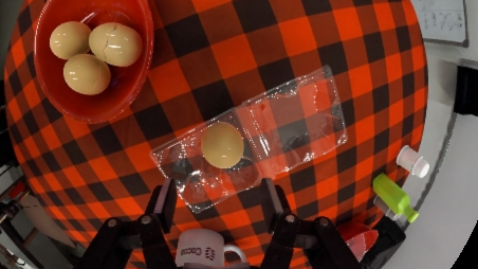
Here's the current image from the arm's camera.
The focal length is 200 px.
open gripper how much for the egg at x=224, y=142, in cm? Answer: roughly 4.2 cm
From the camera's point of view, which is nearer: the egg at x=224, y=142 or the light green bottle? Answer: The egg is closer.
